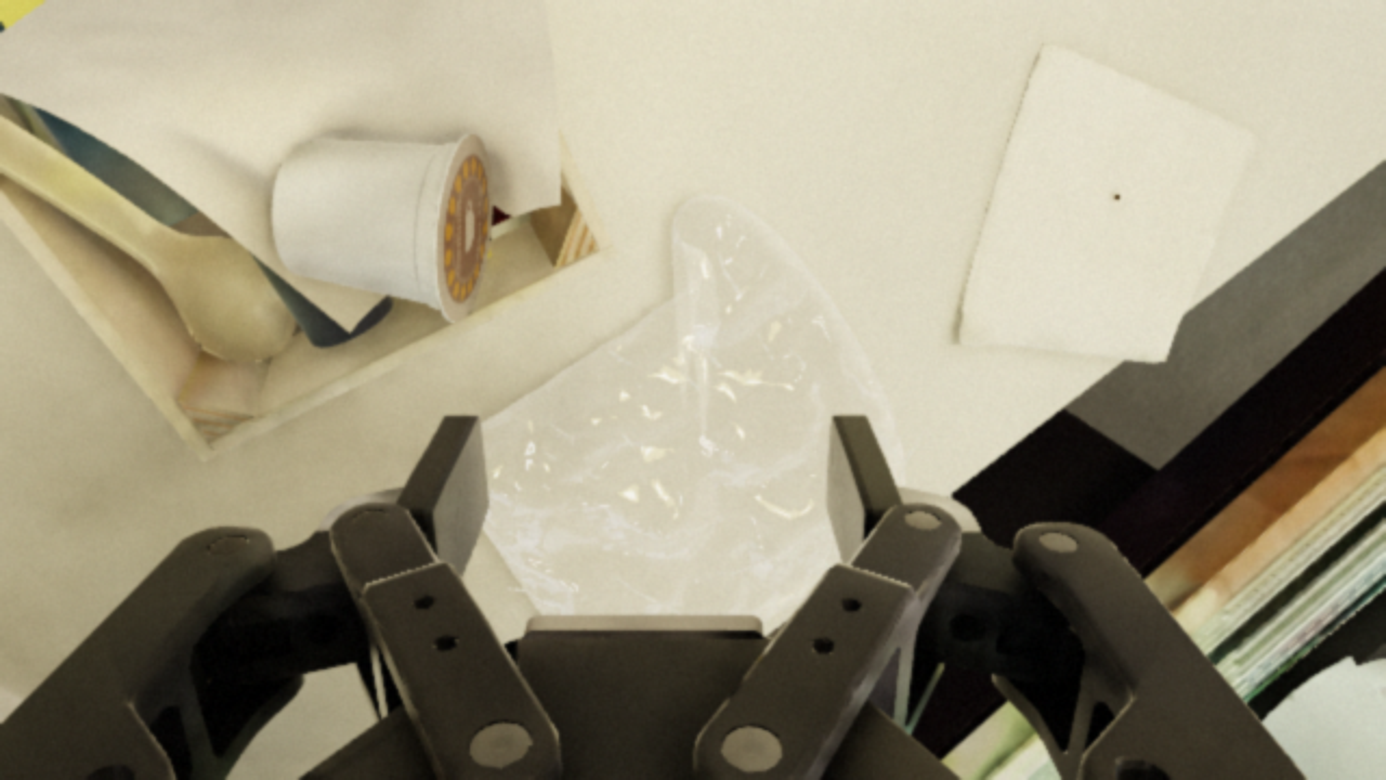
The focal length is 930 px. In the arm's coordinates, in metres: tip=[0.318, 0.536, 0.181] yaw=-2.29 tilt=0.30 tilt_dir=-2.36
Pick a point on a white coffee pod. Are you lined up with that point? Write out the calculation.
White coffee pod: pixel (393, 196)
Where the gripper would land: (544, 238)
Offset right in the image ≈ -0.047 m
Offset up in the image ≈ 0.037 m
Image right, in the arm's axes = (cos(yaw), sin(yaw)) = (cos(-2.29), sin(-2.29)) = (-0.659, -0.752)
Image up, in the arm's axes = (-sin(yaw), cos(yaw)) = (0.752, -0.659)
Move = offset right × image right + offset up × image up = -0.047 × (-0.659, -0.752) + 0.037 × (0.752, -0.659) = (0.059, 0.011) m
Target = tip + move = (0.318, 0.536) + (0.059, 0.011) = (0.377, 0.547) m
Distance to move = √(0.059² + 0.011²) = 0.060 m
Lined up (within 0.02 m)? 0.060 ≥ 0.02, so no
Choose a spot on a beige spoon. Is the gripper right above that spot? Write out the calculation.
Beige spoon: pixel (228, 319)
Where the gripper would land: (544, 238)
Offset right in the image ≈ -0.103 m
Offset up in the image ≈ -0.013 m
Image right, in the arm's axes = (cos(yaw), sin(yaw)) = (cos(-2.29), sin(-2.29)) = (-0.659, -0.752)
Image up, in the arm's axes = (-sin(yaw), cos(yaw)) = (0.752, -0.659)
Move = offset right × image right + offset up × image up = -0.103 × (-0.659, -0.752) + (-0.013) × (0.752, -0.659) = (0.058, 0.086) m
Target = tip + move = (0.318, 0.536) + (0.058, 0.086) = (0.376, 0.622) m
Distance to move = √(0.058² + 0.086²) = 0.104 m
Lined up (within 0.02 m)? 0.104 ≥ 0.02, so no
